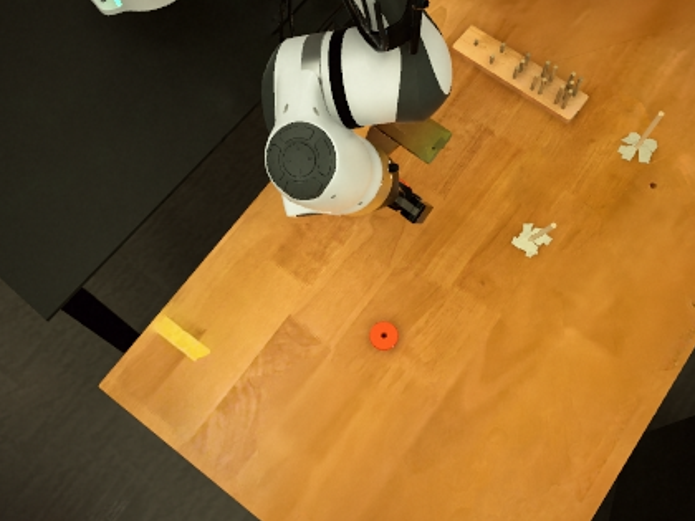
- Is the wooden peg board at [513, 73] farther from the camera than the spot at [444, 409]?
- yes
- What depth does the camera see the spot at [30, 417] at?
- It's 160.7 cm away.
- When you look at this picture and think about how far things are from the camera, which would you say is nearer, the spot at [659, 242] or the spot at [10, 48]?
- The spot at [659, 242] is the nearer one.
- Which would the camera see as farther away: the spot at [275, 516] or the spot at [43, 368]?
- The spot at [43, 368] is farther.
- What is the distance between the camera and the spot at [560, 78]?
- Depth: 106.6 cm.
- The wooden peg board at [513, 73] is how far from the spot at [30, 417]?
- I get 128.2 cm.
